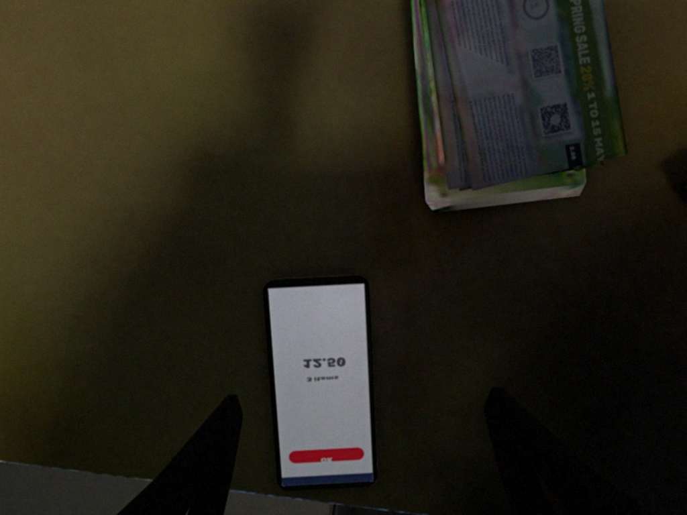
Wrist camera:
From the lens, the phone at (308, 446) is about 220 millimeters away.
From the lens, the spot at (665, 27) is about 206 millimeters away.
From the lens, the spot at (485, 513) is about 236 millimeters away.
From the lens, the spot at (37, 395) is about 224 millimeters away.
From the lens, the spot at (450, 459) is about 232 millimeters away.
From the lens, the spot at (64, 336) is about 221 millimeters away.
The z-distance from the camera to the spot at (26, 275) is 217 millimeters.
